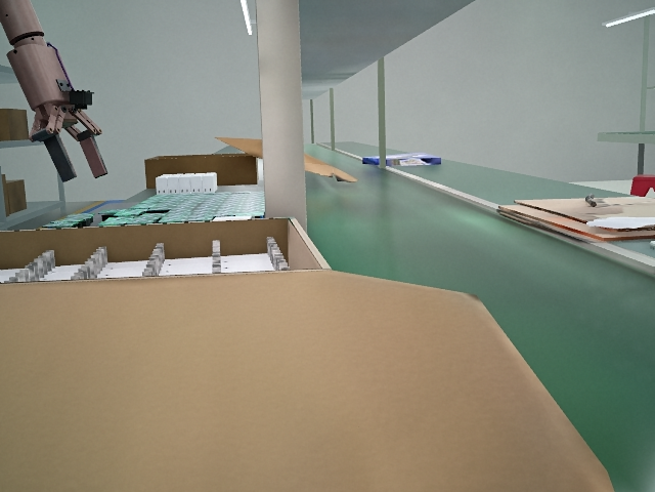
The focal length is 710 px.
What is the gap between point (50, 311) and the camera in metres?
0.370

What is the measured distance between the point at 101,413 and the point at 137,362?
3.7 centimetres

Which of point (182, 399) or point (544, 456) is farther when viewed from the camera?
point (182, 399)

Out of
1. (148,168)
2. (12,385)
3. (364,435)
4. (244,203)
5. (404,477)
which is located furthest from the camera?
(148,168)

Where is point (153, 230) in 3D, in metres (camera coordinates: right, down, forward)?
(-0.160, -0.015, 0.647)

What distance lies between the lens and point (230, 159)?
82.83 inches

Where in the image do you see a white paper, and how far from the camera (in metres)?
(620,222), 1.008 metres

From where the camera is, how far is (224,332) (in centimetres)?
35.5

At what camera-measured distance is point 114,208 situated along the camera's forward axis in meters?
1.575

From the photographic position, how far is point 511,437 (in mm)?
287

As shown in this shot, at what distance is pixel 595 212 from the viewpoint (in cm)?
118.3

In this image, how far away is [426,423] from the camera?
11.56 inches

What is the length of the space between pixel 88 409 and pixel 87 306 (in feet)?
0.283

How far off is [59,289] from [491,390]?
237mm

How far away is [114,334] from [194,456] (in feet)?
0.332

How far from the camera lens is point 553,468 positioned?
10.67 inches

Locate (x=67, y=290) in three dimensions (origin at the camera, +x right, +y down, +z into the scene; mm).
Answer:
(-143, 25, 388)

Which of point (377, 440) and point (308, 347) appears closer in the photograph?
point (377, 440)
